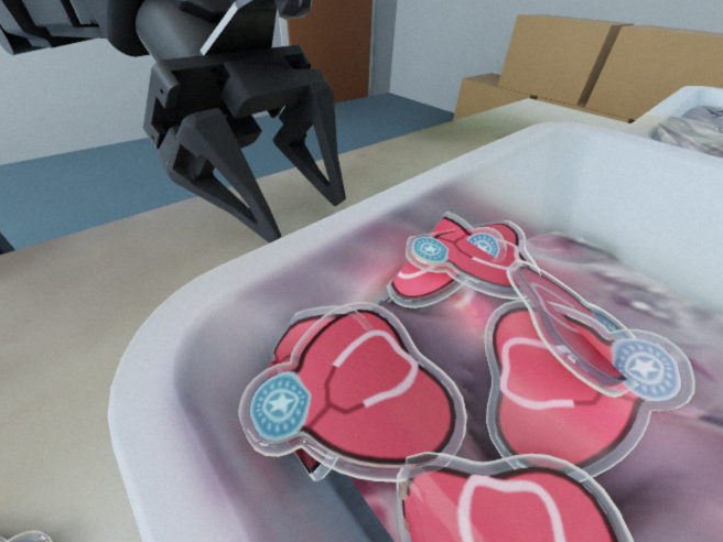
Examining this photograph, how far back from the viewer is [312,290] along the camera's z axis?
4.98 inches

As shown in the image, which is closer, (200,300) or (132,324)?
(200,300)

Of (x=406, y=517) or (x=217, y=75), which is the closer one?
(x=406, y=517)

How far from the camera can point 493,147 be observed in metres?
0.205

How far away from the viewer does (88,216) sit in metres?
1.580

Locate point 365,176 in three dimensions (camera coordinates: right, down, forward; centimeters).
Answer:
(0.5, -10.5, 36.1)

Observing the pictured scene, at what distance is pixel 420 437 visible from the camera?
0.268 feet

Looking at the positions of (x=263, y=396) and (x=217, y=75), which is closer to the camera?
(x=263, y=396)

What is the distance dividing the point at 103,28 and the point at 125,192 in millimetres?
1928

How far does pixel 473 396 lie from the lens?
115 millimetres

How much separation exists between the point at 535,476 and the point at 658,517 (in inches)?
1.29

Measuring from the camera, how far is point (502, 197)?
206mm

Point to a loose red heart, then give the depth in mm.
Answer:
(377, 416), 85 mm

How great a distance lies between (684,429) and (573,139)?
217 millimetres

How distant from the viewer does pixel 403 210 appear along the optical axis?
15.1 centimetres

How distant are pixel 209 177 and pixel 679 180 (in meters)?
0.307

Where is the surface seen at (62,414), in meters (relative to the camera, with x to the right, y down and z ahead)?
(-0.142, 0.068, 0.158)

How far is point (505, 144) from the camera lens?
20.8cm
